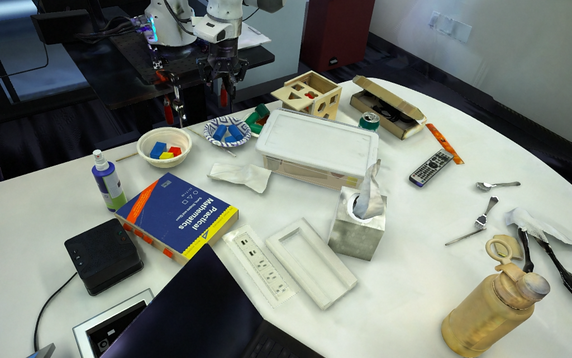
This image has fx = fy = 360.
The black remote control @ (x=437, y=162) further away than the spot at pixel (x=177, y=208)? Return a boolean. True
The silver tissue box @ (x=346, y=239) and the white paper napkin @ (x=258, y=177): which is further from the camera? The white paper napkin
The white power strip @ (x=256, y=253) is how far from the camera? About 878 mm
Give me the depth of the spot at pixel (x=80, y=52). About 1208 mm
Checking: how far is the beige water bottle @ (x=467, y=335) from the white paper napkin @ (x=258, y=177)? About 633 mm
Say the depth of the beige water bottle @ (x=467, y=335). About 698 mm
